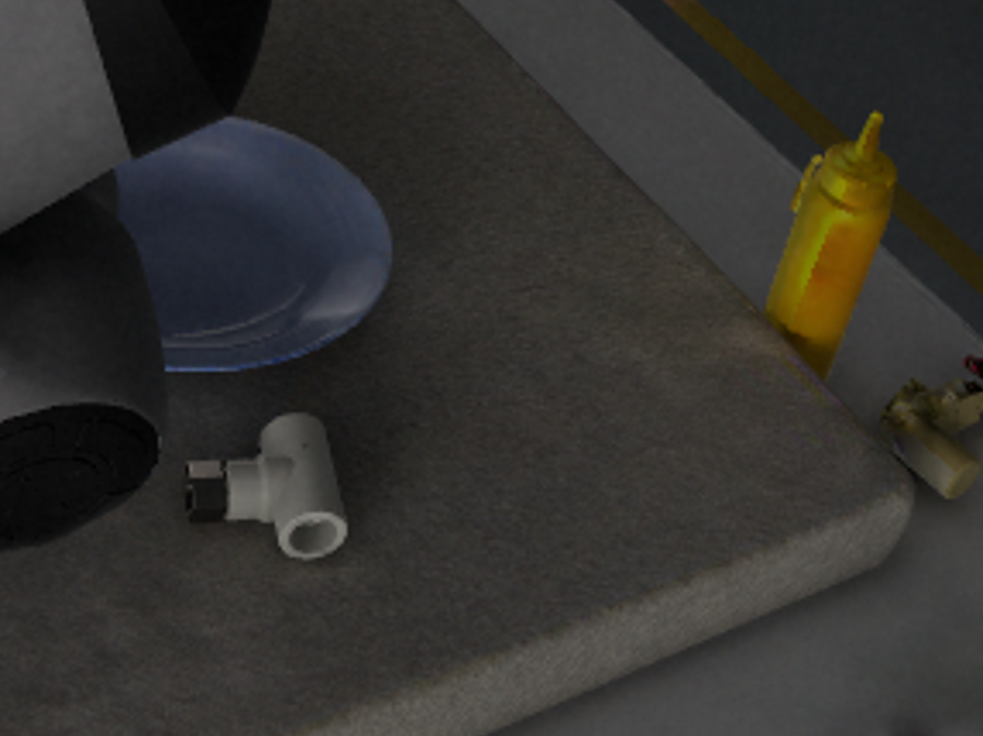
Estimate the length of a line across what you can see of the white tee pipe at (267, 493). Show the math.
Actual size ≈ 6.5 cm
Edges: (186, 513), (336, 477)
Size in the image = sqrt((336 - 186)^2 + (513 - 477)^2) = 154 px
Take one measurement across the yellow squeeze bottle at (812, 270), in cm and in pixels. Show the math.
Actual size ≈ 4.5 cm
Edges: (780, 260), (862, 288)
Size in the image = sqrt((862 - 780)^2 + (288 - 260)^2) = 87 px
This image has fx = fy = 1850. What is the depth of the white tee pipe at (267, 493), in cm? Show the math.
Distance from the camera = focal length * actual size / size in the image = 1850 * 6.5 / 154 = 78.1 cm
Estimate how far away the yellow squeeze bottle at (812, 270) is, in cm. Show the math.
Distance from the camera = focal length * actual size / size in the image = 1850 * 4.5 / 87 = 95.7 cm
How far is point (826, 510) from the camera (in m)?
0.88
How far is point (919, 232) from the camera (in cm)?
246.3
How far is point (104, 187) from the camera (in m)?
0.61
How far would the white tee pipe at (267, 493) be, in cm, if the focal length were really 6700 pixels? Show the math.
Distance from the camera = focal length * actual size / size in the image = 6700 * 6.5 / 154 = 282.8 cm
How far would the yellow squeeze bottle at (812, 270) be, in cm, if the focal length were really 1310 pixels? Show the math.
Distance from the camera = focal length * actual size / size in the image = 1310 * 4.5 / 87 = 67.8 cm
